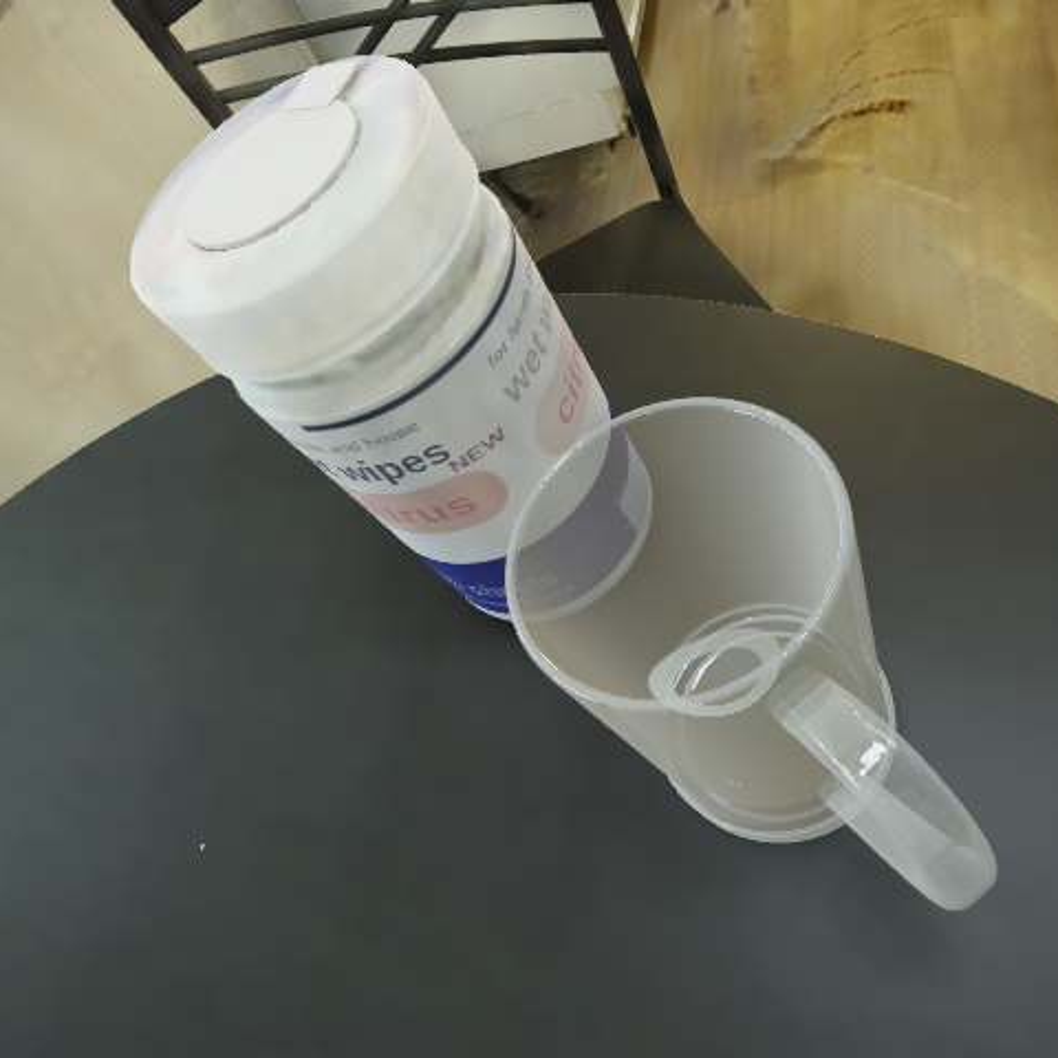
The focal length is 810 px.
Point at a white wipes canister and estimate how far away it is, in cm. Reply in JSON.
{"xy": [391, 219], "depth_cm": 21.3}
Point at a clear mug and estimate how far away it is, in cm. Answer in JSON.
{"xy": [761, 713], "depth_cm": 18.2}
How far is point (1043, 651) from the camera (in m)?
0.289
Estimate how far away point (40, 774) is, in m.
0.456
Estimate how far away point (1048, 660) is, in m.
0.287
